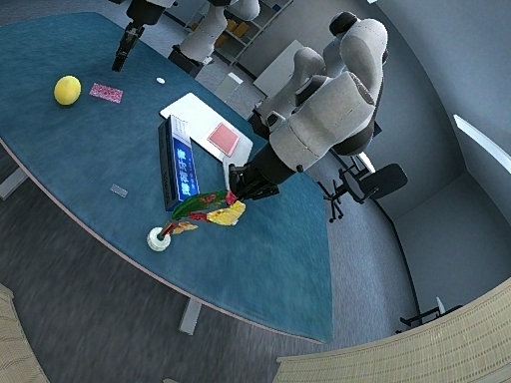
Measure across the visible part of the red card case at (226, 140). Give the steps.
Real span ≈ 8.1 cm
Edges: (214, 130), (235, 147)
Apparent span = sqrt((235 - 214)^2 + (147 - 130)^2) = 27 px
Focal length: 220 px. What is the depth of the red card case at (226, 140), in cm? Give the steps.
Distance = focal length * real span / apparent span = 220 * 8.1 / 27 = 66.0 cm
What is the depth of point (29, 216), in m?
0.62
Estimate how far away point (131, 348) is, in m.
0.66
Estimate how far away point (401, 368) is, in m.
0.52
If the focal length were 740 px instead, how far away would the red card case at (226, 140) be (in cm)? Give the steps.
Distance = focal length * real span / apparent span = 740 * 8.1 / 27 = 222.0 cm
